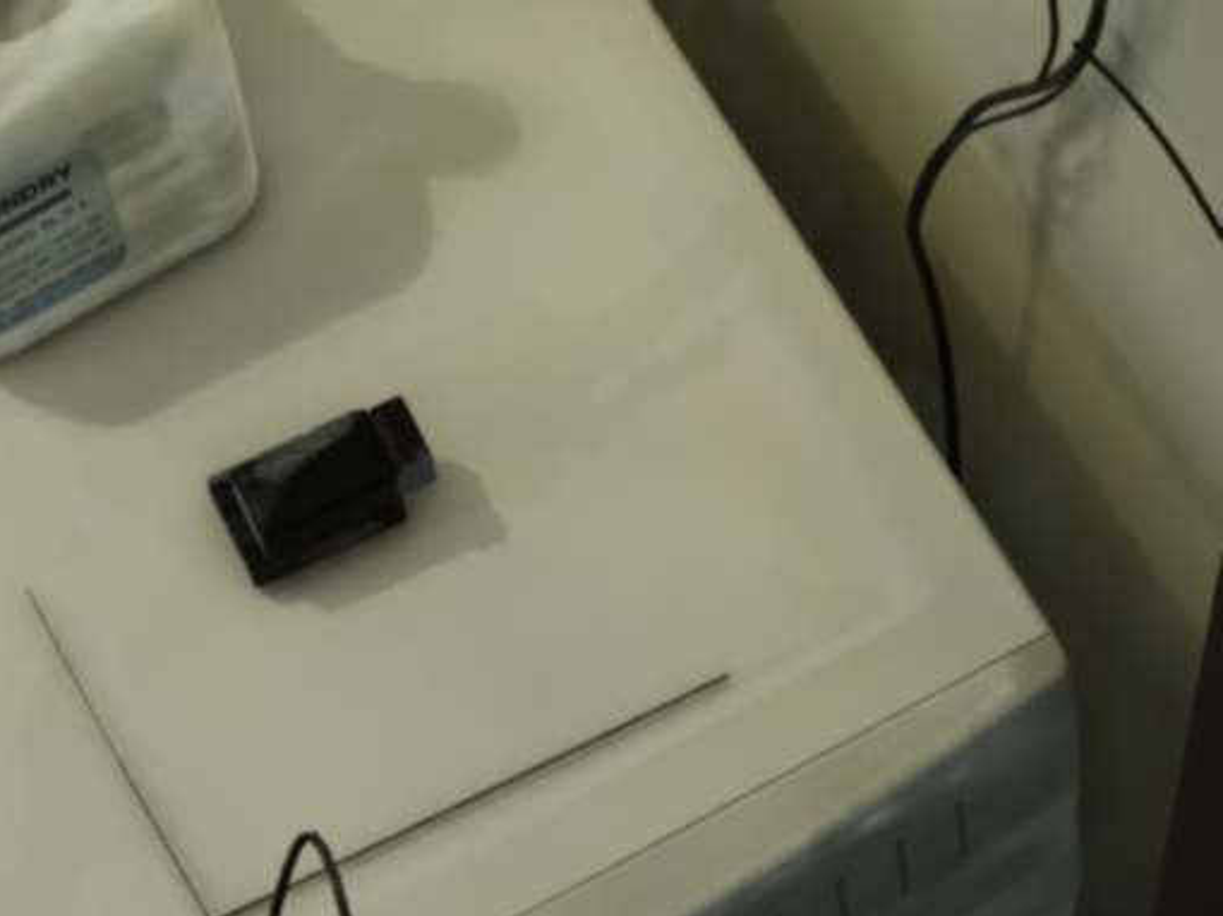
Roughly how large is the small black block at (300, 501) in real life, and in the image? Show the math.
True size ≈ 10.9 cm
Edge pixels: (227, 535), (426, 444)
Apparent size = √((426 − 227)² + (535 − 444)²) = 219 px
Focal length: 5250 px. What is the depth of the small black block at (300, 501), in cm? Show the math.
Depth = focal length × true size ÷ apparent size = 5250 × 10.9 ÷ 219 = 261.3 cm
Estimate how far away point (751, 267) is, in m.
2.614
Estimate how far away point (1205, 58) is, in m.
2.292
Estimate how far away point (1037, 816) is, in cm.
261.3
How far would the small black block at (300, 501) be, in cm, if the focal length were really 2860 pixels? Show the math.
Depth = focal length × true size ÷ apparent size = 2860 × 10.9 ÷ 219 = 142.3 cm
